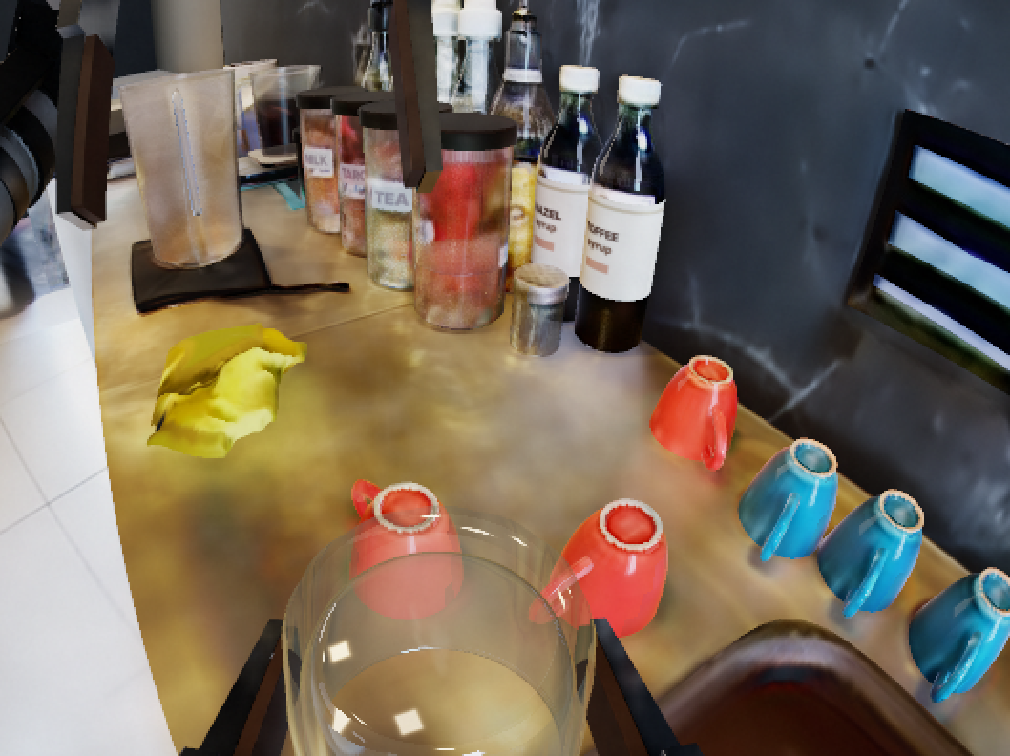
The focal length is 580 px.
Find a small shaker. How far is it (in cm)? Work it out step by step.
Pixel: (539, 340)
Opposite edges: (511, 324), (561, 329)
Size in the image = √((561 − 511)² + (329 − 324)²) = 50 px
Physical size ≈ 4.2 cm
Depth = focal length × physical size ÷ size in the image = 580 × 4.2 ÷ 50 = 48.7 cm
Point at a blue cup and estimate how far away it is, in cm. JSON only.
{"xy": [785, 501], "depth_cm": 29.4}
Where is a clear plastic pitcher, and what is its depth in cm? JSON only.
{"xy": [205, 176], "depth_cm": 58.6}
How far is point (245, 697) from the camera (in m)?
0.090
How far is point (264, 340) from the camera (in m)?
0.468
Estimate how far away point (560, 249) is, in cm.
50.1
